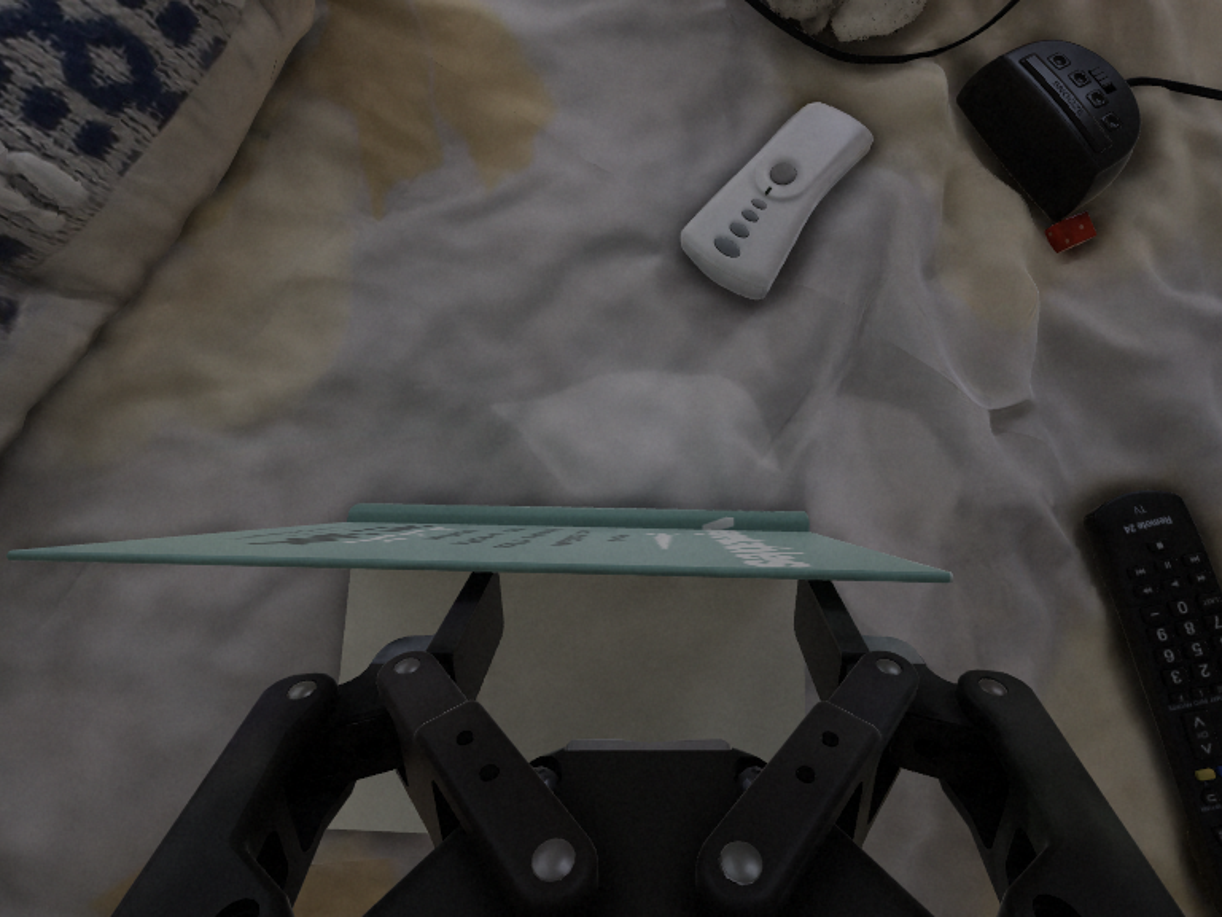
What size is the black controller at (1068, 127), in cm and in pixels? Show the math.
Real size ≈ 9.5 cm
Opposite edges: (1007, 51), (1111, 182)
Size in pixels = sqrt((1111 - 1007)^2 + (182 - 51)^2) = 167 px
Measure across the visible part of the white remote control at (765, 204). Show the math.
Real size ≈ 12.9 cm
Opposite edges: (712, 279), (834, 108)
Size in pixels = sqrt((834 - 712)^2 + (279 - 108)^2) = 210 px
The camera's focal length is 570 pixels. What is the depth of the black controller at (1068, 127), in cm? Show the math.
Depth = focal length * real size / size in pixels = 570 * 9.5 / 167 = 32.4 cm
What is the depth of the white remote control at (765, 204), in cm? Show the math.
Depth = focal length * real size / size in pixels = 570 * 12.9 / 210 = 35.0 cm
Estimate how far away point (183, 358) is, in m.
0.32
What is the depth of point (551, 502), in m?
0.32
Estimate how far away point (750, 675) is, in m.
0.28
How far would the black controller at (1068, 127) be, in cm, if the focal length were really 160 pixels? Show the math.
Depth = focal length * real size / size in pixels = 160 * 9.5 / 167 = 9.1 cm
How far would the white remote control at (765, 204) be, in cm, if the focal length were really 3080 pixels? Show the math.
Depth = focal length * real size / size in pixels = 3080 * 12.9 / 210 = 189.2 cm
